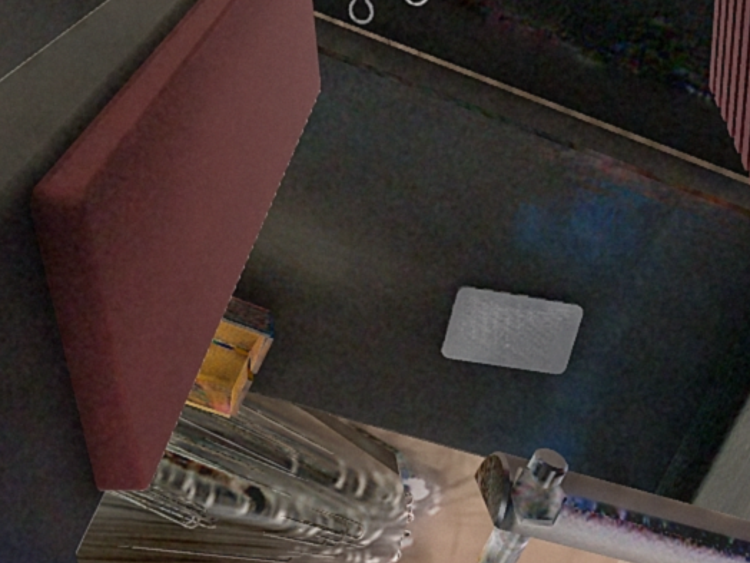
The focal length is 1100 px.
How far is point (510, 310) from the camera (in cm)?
31.6
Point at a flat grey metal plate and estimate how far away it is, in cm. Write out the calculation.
Location: (497, 334)
Opposite edges: (449, 320), (573, 340)
Span in the image = √((573 − 449)² + (340 − 320)²) = 126 px
Actual span ≈ 3.8 cm
Depth = focal length × actual span / span in the image = 1100 × 3.8 / 126 = 33.2 cm
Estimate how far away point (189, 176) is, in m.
0.078
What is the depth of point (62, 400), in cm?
6.3
